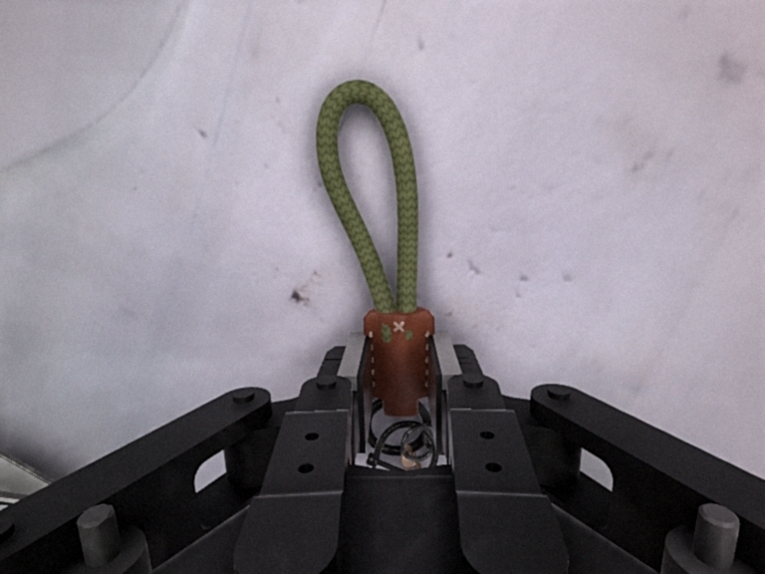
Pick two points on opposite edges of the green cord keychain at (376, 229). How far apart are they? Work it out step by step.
Physical size ≈ 12.8 cm
Endpoints: (352, 79), (414, 465)
Size in pixels = √((414 − 352)² + (465 − 79)²) = 391 px
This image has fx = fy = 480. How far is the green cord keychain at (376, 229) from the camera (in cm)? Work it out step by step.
Distance = focal length × physical size / size in pixels = 480 × 12.8 / 391 = 15.7 cm
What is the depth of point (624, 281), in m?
0.15
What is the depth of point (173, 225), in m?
0.15
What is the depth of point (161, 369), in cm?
16.5
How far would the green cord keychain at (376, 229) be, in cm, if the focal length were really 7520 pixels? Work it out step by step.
Distance = focal length × physical size / size in pixels = 7520 × 12.8 / 391 = 246.2 cm
